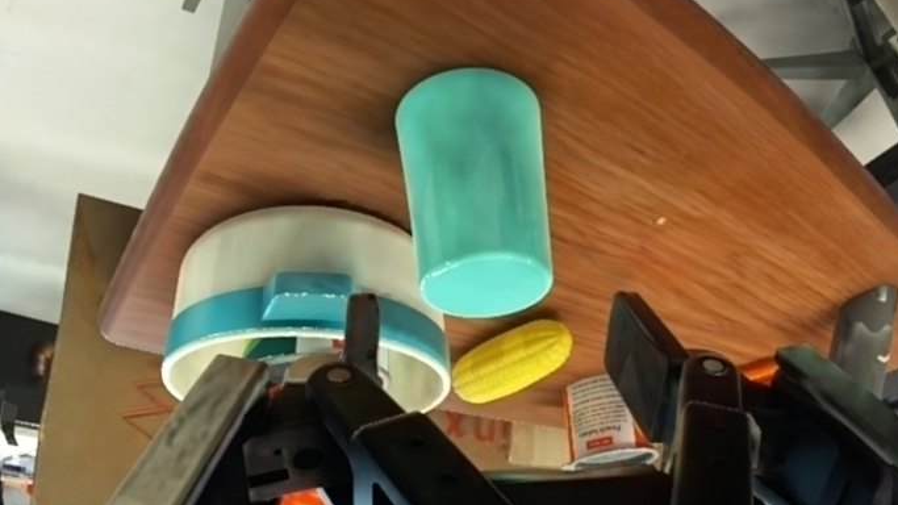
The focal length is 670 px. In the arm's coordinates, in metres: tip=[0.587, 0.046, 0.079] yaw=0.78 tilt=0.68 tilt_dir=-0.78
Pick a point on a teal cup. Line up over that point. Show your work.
Teal cup: pixel (483, 211)
Spot straight below the gripper: (490, 267)
Gap right in the picture: about -0.001 m
Gap up in the picture: about 0.007 m
Picture right, in the arm's axes = (cos(yaw), sin(yaw)) = (cos(0.78), sin(0.78)) = (0.711, 0.703)
Picture up, in the arm's axes = (-sin(yaw), cos(yaw)) = (-0.703, 0.711)
Move = gap right * picture right + gap up * picture up = -0.001 * (0.711, 0.703) + 0.007 * (-0.703, 0.711) = (-0.006, 0.004) m
Target = tip + move = (0.587, 0.046) + (-0.006, 0.004) = (0.581, 0.050) m
Length of the move = sqrt((-0.006)^2 + 0.004^2) = 0.007 m
Already lined up (within 0.02 m)? 0.007 < 0.02, so yes
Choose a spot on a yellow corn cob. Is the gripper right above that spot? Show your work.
Yellow corn cob: pixel (502, 357)
Spot straight below the gripper: (490, 267)
Gap right in the picture: about 0.037 m
Gap up in the picture: about -0.180 m
Picture right, in the arm's axes = (cos(yaw), sin(yaw)) = (cos(0.78), sin(0.78)) = (0.711, 0.703)
Picture up, in the arm's axes = (-sin(yaw), cos(yaw)) = (-0.703, 0.711)
Move = gap right * picture right + gap up * picture up = 0.037 * (0.711, 0.703) + (-0.180) * (-0.703, 0.711) = (0.153, -0.102) m
Target = tip + move = (0.587, 0.046) + (0.153, -0.102) = (0.740, -0.056) m
Length of the move = sqrt(0.153^2 + (-0.102)^2) = 0.184 m
Lined up (within 0.02 m)? 0.184 >= 0.02, so no
